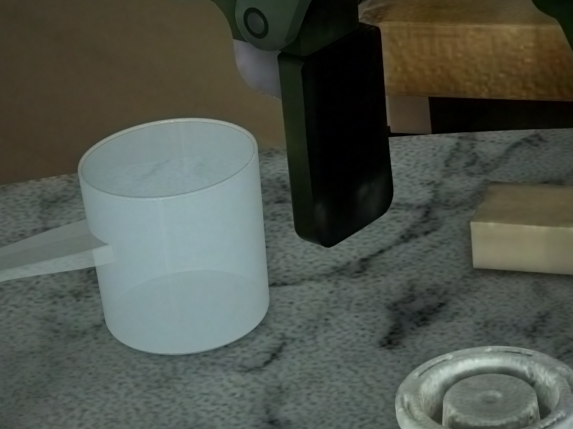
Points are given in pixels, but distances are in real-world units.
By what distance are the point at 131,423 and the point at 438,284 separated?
9.9cm

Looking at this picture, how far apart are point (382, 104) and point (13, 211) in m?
0.285

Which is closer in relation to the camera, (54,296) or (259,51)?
(259,51)

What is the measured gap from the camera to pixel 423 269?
632mm

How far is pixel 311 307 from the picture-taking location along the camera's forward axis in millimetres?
619

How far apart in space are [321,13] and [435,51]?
1.497 ft

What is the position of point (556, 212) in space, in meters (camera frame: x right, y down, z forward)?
(0.073, -0.001, 0.622)

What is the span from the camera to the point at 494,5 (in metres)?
0.859

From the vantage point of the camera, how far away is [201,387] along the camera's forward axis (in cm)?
58.8

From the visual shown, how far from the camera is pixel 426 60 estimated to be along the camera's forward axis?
85.8 centimetres

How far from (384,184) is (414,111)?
571mm

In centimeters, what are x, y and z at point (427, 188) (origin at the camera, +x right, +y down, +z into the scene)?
(4.1, -0.8, 67.5)

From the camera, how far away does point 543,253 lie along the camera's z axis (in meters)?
0.620

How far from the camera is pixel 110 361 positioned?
604mm

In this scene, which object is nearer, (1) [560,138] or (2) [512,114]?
(1) [560,138]

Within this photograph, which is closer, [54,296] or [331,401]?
[331,401]

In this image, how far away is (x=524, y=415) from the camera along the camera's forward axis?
16.12 inches
